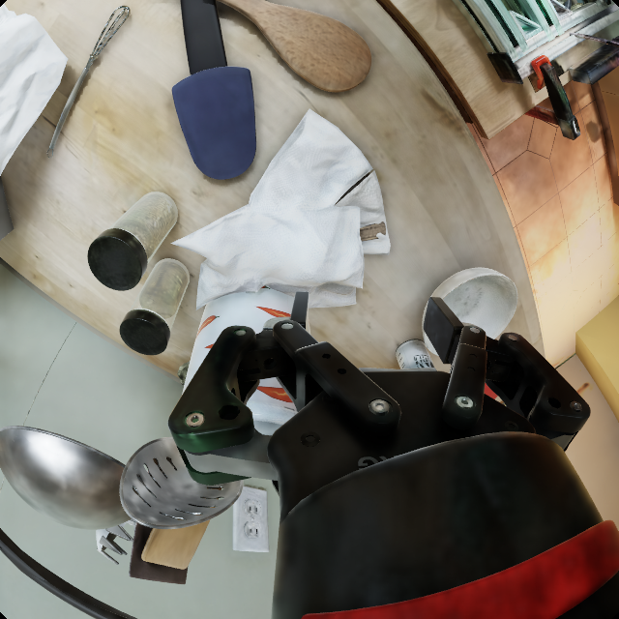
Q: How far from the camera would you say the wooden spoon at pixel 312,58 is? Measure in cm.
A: 18.3cm
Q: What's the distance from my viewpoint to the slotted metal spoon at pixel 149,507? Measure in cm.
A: 9.5cm
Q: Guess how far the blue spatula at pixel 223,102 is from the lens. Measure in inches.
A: 8.1in
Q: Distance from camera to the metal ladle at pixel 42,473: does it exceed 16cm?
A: no
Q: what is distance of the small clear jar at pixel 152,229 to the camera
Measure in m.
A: 0.219m
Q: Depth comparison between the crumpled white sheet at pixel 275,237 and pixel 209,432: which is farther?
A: the crumpled white sheet at pixel 275,237
